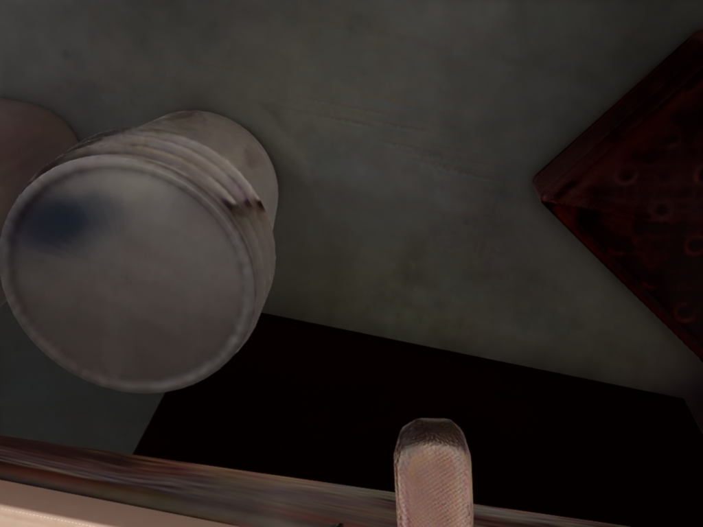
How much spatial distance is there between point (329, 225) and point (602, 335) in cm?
44.2

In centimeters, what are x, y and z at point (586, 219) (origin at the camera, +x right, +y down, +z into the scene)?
(31.2, -5.8, 106.8)

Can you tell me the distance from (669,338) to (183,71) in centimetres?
80.6

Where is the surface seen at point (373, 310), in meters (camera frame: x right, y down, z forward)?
(0.034, 0.072, 1.224)

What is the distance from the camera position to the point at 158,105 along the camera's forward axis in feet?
3.677

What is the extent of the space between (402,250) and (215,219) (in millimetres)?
401

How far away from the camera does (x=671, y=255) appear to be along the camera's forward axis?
1079 millimetres

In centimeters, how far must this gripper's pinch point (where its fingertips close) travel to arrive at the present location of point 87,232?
71.2

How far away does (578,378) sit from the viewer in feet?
4.066

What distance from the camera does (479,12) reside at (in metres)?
1.036

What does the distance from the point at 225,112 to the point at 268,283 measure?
1.012 feet

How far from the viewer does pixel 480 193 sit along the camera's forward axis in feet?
3.723

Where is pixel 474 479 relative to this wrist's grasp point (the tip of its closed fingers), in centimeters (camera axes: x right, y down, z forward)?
(12.4, 18.2, 74.2)

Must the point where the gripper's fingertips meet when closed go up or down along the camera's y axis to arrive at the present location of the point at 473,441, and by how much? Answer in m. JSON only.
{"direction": "down", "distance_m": 0.152}

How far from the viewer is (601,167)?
103.8 centimetres

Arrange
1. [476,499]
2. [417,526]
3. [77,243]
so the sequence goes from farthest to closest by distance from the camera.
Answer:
[476,499] → [77,243] → [417,526]

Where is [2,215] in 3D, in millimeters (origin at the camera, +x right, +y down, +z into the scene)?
(-408, -57, 941)

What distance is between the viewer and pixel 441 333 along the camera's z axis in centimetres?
123.1

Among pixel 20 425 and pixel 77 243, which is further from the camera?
pixel 20 425

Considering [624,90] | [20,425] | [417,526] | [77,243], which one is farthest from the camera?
[20,425]

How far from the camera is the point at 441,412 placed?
3.568ft

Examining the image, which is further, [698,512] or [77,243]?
[698,512]

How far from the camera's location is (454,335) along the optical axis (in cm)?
123.0

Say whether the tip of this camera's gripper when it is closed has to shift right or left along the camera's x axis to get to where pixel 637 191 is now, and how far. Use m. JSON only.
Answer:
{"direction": "right", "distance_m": 0.348}

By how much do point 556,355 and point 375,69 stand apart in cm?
51.4

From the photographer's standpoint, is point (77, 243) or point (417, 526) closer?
point (417, 526)

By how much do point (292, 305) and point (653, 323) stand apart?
541mm
